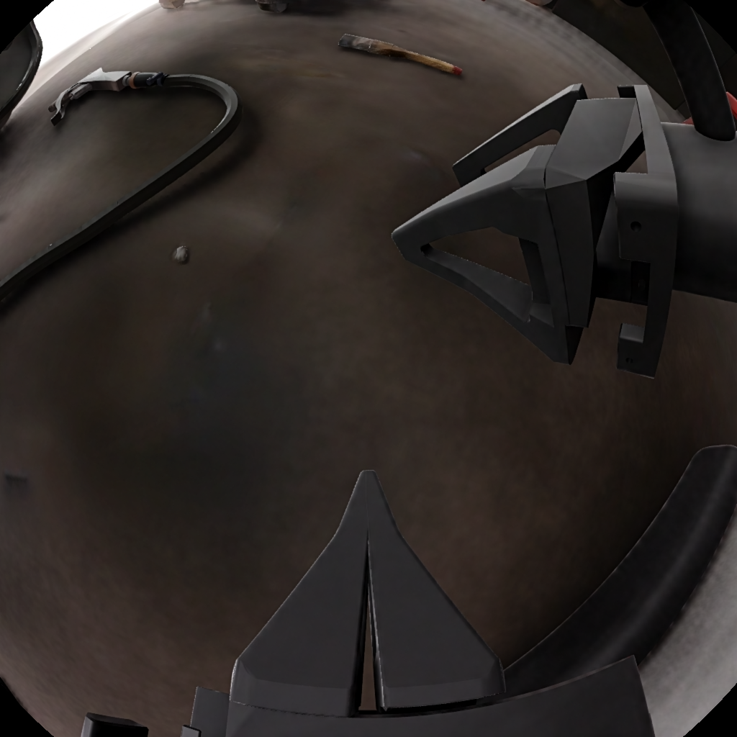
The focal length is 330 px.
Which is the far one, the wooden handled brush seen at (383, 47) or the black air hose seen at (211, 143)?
Farther: the wooden handled brush

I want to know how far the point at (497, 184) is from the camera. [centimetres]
The point at (497, 184) sits about 6.4 centimetres away.

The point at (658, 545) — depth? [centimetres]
14.8 centimetres, roughly.

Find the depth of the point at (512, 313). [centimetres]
Estimated at 10.3 centimetres.

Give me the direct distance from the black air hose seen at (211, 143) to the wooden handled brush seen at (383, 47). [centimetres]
Close to 28.7 centimetres.

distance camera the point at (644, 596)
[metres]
I'd say 0.120 metres.

